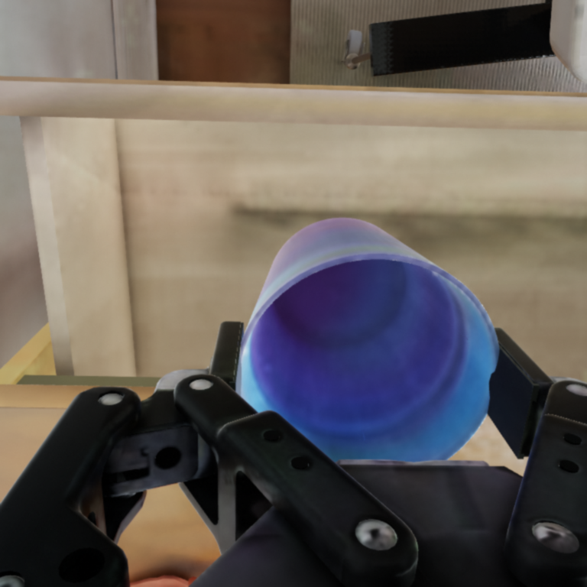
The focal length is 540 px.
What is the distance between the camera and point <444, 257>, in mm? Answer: about 475 mm
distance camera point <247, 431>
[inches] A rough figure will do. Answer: about 4 in
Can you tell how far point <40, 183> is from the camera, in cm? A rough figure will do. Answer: about 31 cm
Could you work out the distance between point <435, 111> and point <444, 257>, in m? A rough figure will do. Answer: about 0.22 m
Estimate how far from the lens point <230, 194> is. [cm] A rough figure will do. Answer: about 45 cm
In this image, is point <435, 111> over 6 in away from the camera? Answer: yes
